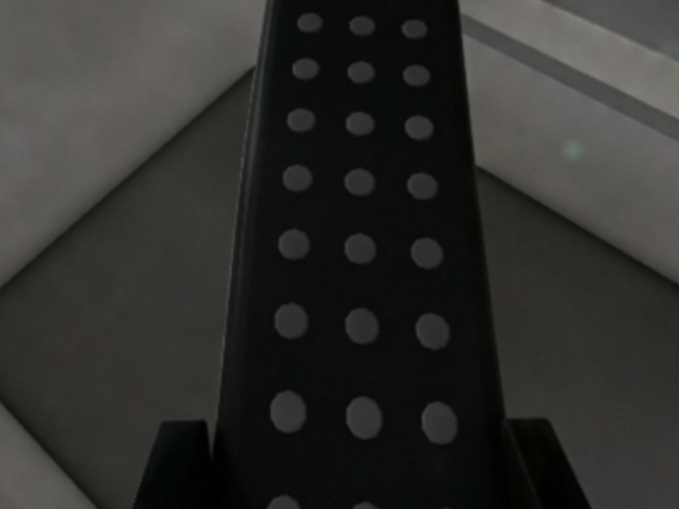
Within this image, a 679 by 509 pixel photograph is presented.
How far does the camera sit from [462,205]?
0.109m

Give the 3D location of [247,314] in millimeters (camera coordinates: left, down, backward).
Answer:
(16, 10, -100)

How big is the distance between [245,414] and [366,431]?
2.0 cm

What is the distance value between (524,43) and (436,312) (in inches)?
4.37

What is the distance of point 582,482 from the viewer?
35.2 centimetres

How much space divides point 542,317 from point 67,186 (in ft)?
1.117

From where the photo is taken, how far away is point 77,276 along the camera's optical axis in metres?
0.389

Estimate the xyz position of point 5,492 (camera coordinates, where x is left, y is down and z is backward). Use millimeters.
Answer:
(141, 98, -250)

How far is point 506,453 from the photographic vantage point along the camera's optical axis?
9.3 centimetres

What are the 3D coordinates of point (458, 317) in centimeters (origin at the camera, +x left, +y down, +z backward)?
(-2.1, 1.0, -10.1)

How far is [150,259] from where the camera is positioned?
0.396 m

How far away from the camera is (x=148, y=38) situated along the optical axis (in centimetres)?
34.6

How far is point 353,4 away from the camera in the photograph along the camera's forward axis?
0.126 m

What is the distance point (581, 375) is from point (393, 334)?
31.9 centimetres

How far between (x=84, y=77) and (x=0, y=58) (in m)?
0.057

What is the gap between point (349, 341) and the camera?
0.324 feet

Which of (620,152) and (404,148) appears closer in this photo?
(404,148)

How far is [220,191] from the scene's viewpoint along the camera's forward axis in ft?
1.376

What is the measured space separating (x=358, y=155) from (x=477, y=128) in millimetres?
315
